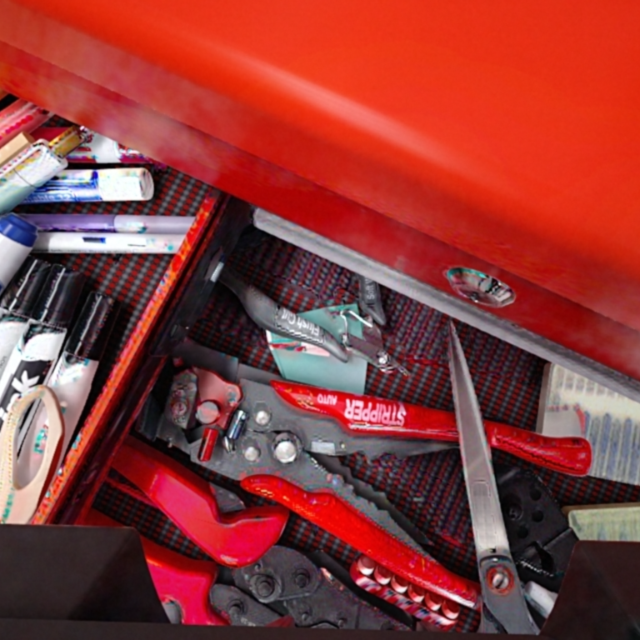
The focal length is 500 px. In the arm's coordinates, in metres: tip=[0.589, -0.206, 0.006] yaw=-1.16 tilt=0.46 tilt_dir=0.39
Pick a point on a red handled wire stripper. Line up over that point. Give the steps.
Red handled wire stripper: at (261, 450)
Where the gripper would land: (355, 546)
Gap right in the picture ~ -0.045 m
Gap up in the picture ~ 0.040 m
Picture right, in the arm's axes = (cos(yaw), sin(yaw)) = (cos(-1.16), sin(-1.16)) = (0.399, -0.917)
Picture up, in the arm's axes = (-sin(yaw), cos(yaw)) = (0.917, 0.399)
Move = gap right * picture right + gap up * picture up = -0.045 * (0.399, -0.917) + 0.040 * (0.917, 0.399) = (0.019, 0.057) m
Target = tip + move = (0.589, -0.206) + (0.019, 0.057) = (0.608, -0.149) m
Length of the move = sqrt(0.019**2 + 0.057**2) = 0.060 m
Lined up to begin with (within 0.02 m)? 0.060 >= 0.02, so no
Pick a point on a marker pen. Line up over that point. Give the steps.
Marker pen: at (14, 242)
Where the gripper would land: (355, 546)
Gap right in the picture ~ -0.131 m
Gap up in the picture ~ 0.119 m
Picture right, in the arm's axes = (cos(yaw), sin(yaw)) = (cos(-1.16), sin(-1.16)) = (0.399, -0.917)
Picture up, in the arm's axes = (-sin(yaw), cos(yaw)) = (0.917, 0.399)
Move = gap right * picture right + gap up * picture up = -0.131 * (0.399, -0.917) + 0.119 * (0.917, 0.399) = (0.057, 0.168) m
Target = tip + move = (0.589, -0.206) + (0.057, 0.168) = (0.646, -0.038) m
Length of the move = sqrt(0.057**2 + 0.168**2) = 0.177 m
Lined up to begin with (within 0.02 m)? 0.177 >= 0.02, so no
